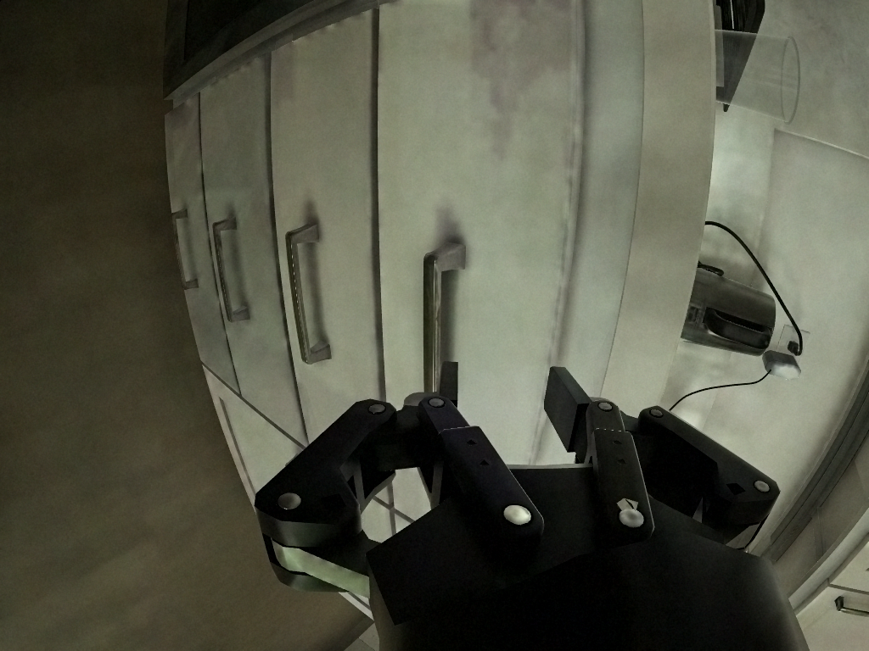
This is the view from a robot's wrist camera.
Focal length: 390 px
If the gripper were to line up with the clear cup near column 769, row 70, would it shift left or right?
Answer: right
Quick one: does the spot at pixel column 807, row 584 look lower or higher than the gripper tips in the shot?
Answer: lower
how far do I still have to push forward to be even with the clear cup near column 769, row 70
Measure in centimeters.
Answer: 4 cm
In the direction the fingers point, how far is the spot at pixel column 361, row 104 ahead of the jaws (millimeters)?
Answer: 161 mm
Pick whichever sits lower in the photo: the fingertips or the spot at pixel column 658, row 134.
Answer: the fingertips
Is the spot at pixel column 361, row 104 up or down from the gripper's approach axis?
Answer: up
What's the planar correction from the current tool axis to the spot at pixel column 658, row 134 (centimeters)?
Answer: 8 cm right, then 12 cm up
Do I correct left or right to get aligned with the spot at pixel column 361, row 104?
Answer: left
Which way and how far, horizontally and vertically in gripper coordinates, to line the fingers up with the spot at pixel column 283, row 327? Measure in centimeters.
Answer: 22 cm left, then 7 cm down
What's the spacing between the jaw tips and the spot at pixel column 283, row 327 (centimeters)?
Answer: 37 cm
